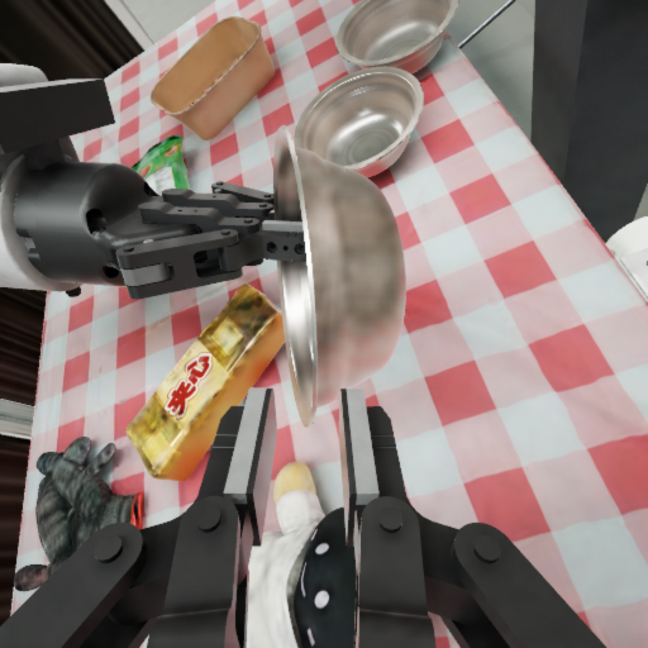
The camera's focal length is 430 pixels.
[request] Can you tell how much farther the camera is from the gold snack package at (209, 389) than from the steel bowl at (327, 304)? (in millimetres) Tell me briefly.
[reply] I'd say 213 millimeters.
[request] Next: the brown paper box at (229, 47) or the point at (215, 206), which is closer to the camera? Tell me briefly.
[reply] The point at (215, 206), by the look of it.
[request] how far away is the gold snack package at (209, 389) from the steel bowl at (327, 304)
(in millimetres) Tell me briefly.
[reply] Roughly 242 millimeters.
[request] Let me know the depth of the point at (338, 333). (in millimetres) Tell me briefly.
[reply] Depth: 150 millimeters.
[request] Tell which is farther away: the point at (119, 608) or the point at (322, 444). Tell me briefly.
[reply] The point at (322, 444) is further.
